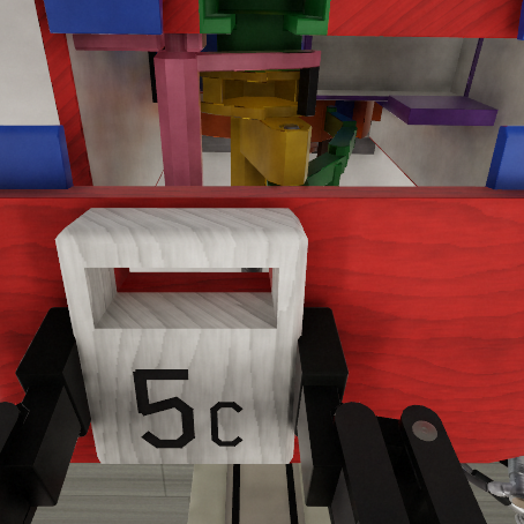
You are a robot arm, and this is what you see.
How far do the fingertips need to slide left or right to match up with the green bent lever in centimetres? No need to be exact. right by 5 cm
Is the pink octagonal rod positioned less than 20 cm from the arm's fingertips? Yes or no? yes
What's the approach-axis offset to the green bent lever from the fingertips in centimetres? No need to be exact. 11 cm
